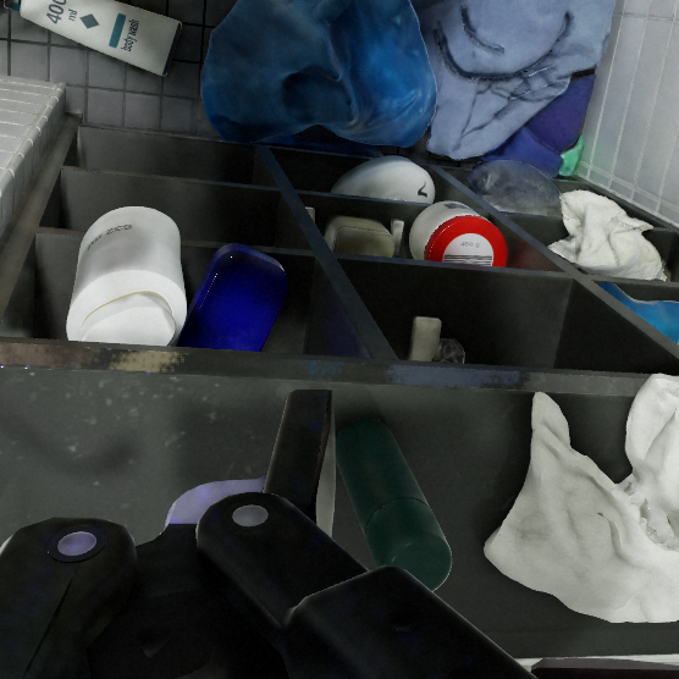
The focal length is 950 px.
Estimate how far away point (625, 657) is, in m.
0.71
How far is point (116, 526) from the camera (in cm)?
10.7
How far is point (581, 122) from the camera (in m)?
1.50
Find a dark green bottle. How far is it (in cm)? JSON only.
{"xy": [368, 482], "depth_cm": 52.3}
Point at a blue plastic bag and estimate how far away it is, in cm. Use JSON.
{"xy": [254, 78], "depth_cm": 124.7}
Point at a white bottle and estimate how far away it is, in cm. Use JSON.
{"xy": [139, 247], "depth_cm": 67.8}
